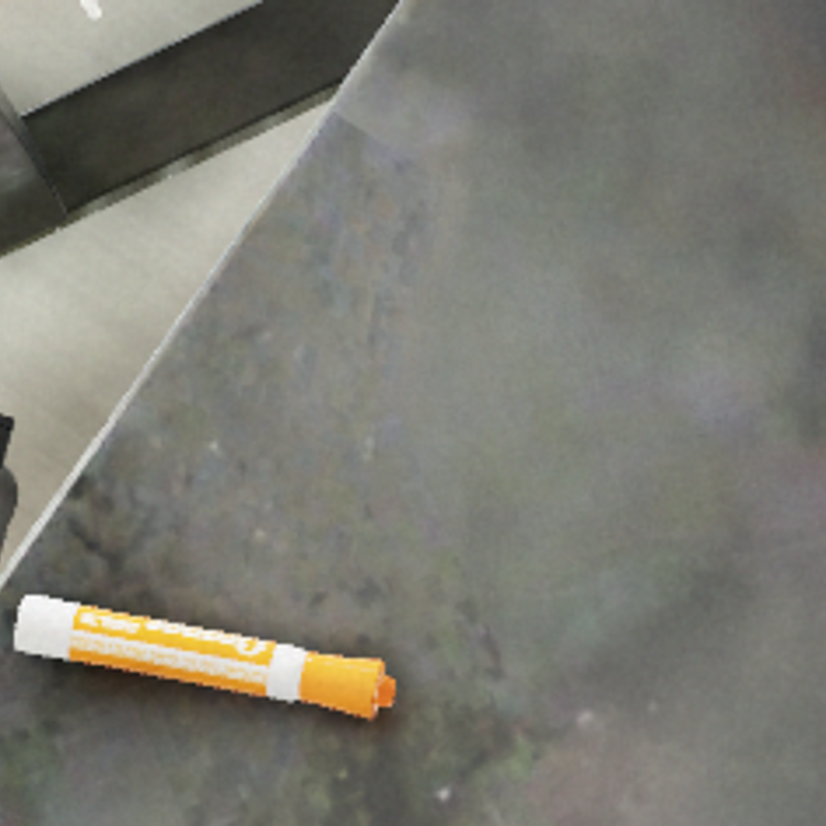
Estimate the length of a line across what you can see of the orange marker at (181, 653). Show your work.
Physical span ≈ 9.0 cm
Edge pixels: (17, 620), (300, 677)
Span in the image = √((300 - 17)² + (677 - 620)²) = 289 px
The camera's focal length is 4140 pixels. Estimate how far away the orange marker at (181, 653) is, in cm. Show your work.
Distance from the camera = focal length × physical span / span in the image = 4140 × 9.0 / 289 = 128.9 cm
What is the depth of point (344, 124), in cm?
131.9
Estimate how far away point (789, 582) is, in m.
1.285
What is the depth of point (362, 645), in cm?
129.7
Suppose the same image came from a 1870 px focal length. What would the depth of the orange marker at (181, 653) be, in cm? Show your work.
Distance from the camera = focal length × physical span / span in the image = 1870 × 9.0 / 289 = 58.2 cm
